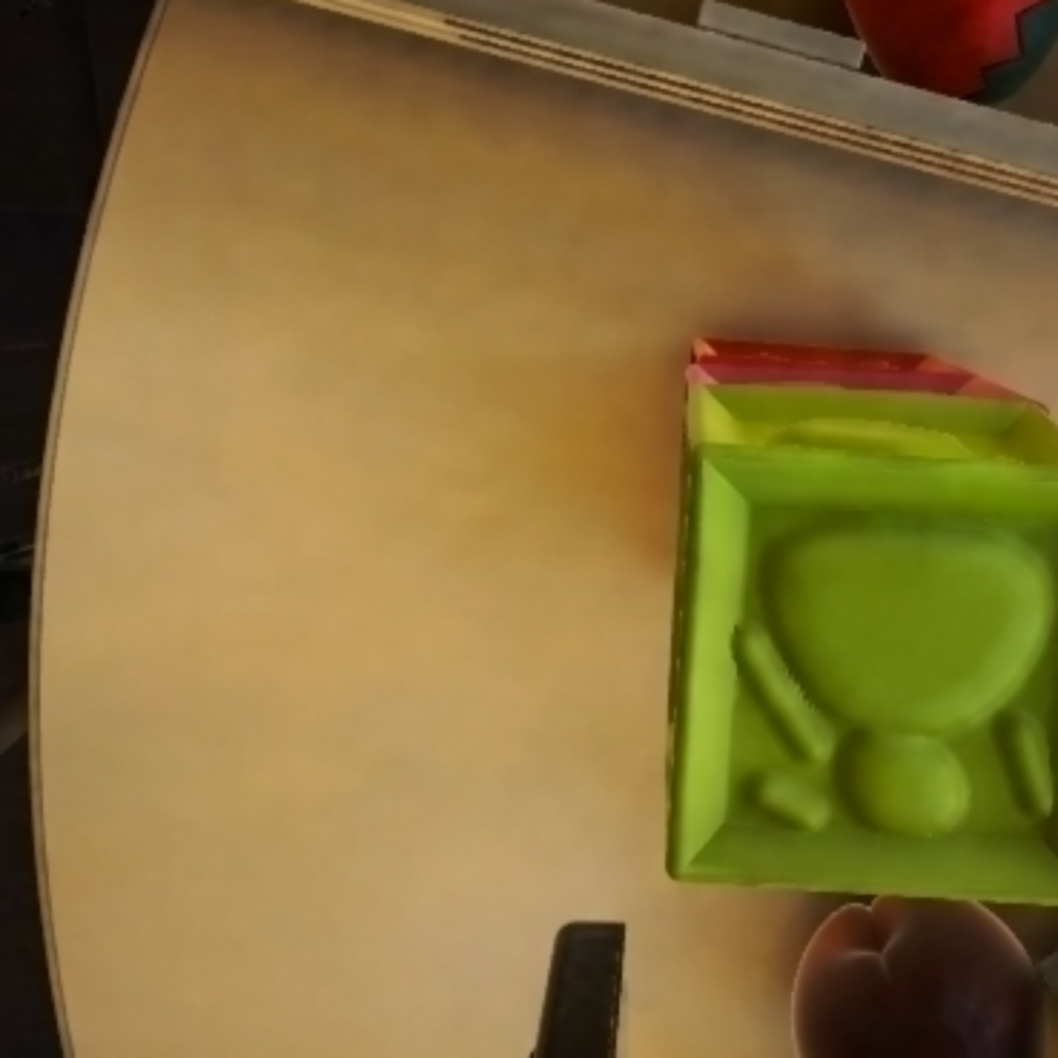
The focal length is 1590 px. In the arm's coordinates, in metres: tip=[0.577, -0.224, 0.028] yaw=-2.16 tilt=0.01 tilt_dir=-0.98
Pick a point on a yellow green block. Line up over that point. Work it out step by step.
Yellow green block: at (921, 746)
Where the gripper would land: (947, 857)
Offset right in the picture ≈ -0.003 m
Offset up in the picture ≈ 0.014 m
Picture right, in the arm's axes = (cos(yaw), sin(yaw)) = (cos(-2.16), sin(-2.16)) = (-0.556, -0.831)
Picture up, in the arm's axes = (-sin(yaw), cos(yaw)) = (0.831, -0.556)
Move = offset right × picture right + offset up × picture up = -0.003 × (-0.556, -0.831) + 0.014 × (0.831, -0.556) = (0.013, -0.005) m
Target = tip + move = (0.577, -0.224) + (0.013, -0.005) = (0.590, -0.229) m
Distance to move = √(0.013² + (-0.005)²) = 0.014 m
Lined up before moving (within 0.02 m)? 0.014 < 0.02, so yes
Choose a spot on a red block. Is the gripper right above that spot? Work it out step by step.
Red block: at (870, 362)
Where the gripper would land: (947, 857)
Offset right in the picture ≈ 0.007 m, after correcting for the viewing angle (in raw pixels, the point is left of the landing spot)
Offset up in the picture ≈ 0.050 m
Picture right, in the arm's axes = (cos(yaw), sin(yaw)) = (cos(-2.16), sin(-2.16)) = (-0.556, -0.831)
Picture up, in the arm's axes = (-sin(yaw), cos(yaw)) = (0.831, -0.556)
Move = offset right × picture right + offset up × picture up = 0.007 × (-0.556, -0.831) + 0.050 × (0.831, -0.556) = (0.038, -0.034) m
Target = tip + move = (0.577, -0.224) + (0.038, -0.034) = (0.615, -0.258) m
Distance to move = √(0.038² + (-0.034)²) = 0.051 m
Lined up (within 0.02 m)? 0.051 ≥ 0.02, so no
